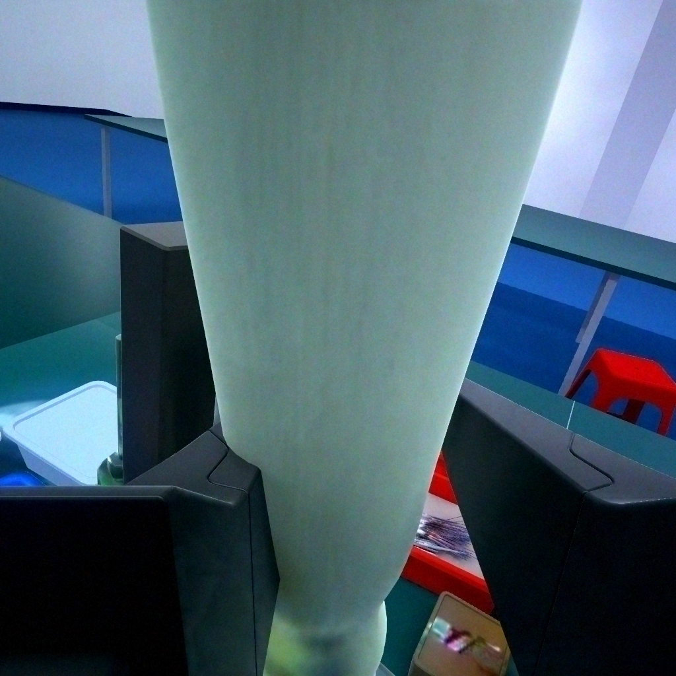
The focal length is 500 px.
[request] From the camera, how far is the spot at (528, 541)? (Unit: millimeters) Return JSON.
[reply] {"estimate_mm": 71}
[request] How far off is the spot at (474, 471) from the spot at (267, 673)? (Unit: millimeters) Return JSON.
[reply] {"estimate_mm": 82}
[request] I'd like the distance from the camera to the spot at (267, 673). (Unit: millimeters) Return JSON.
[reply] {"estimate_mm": 125}
